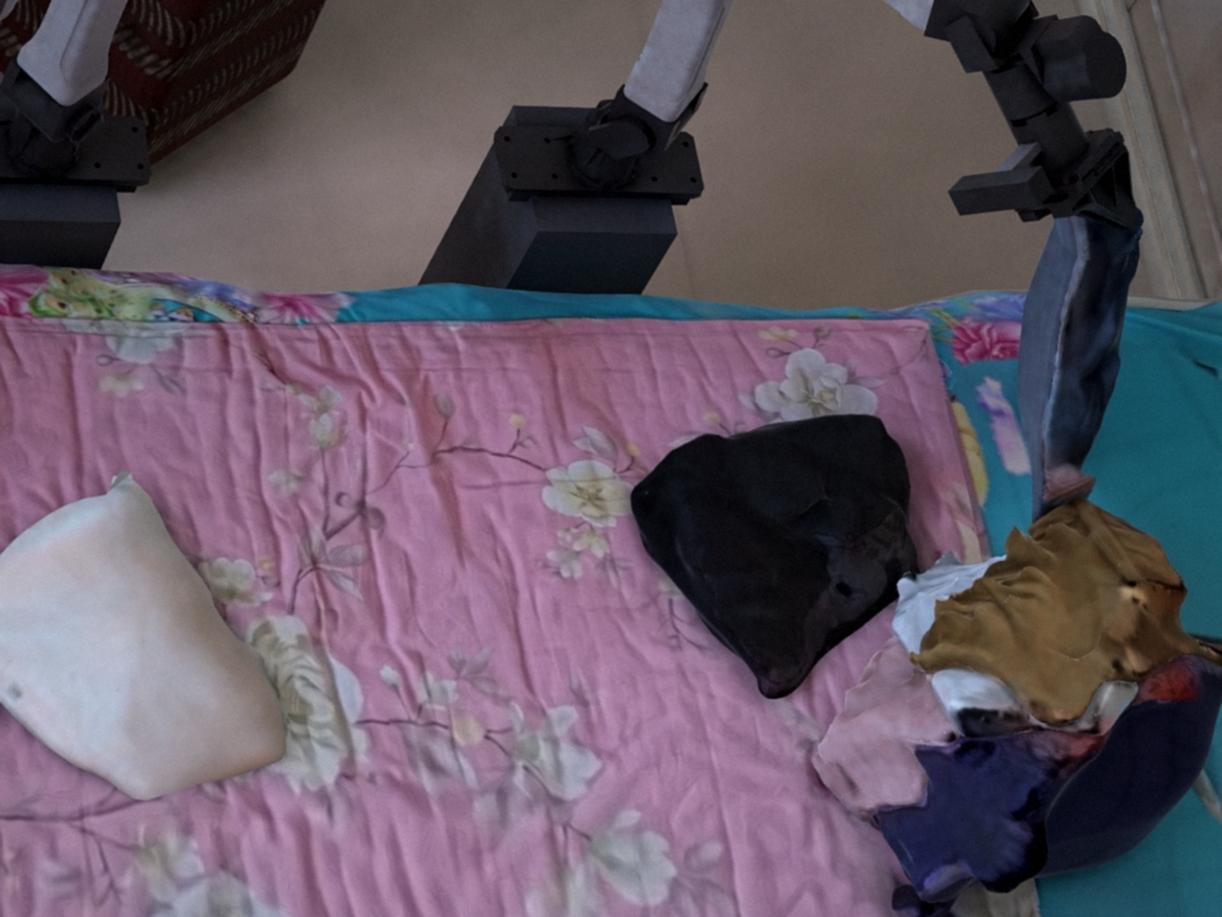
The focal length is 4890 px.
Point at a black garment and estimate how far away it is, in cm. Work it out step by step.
Position in the image: (811, 526)
Opposite edges: (721, 435), (871, 618)
Apparent span = sqrt((871 - 721)**2 + (618 - 435)**2) = 237 px
Real span ~ 21.5 cm
Distance = focal length * real span / apparent span = 4890 * 21.5 / 237 = 443.6 cm
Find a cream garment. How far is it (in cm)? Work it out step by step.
Position in the image: (110, 666)
Opposite edges: (26, 530), (204, 782)
Apparent span = sqrt((204 - 26)**2 + (782 - 530)**2) = 309 px
Real span ~ 26.3 cm
Distance = focal length * real span / apparent span = 4890 * 26.3 / 309 = 416.2 cm
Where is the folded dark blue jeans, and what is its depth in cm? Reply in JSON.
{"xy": [1062, 341], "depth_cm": 436.7}
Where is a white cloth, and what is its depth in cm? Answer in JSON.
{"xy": [1000, 708], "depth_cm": 417.9}
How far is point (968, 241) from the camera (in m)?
5.366
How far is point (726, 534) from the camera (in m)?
4.371
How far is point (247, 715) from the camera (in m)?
4.165
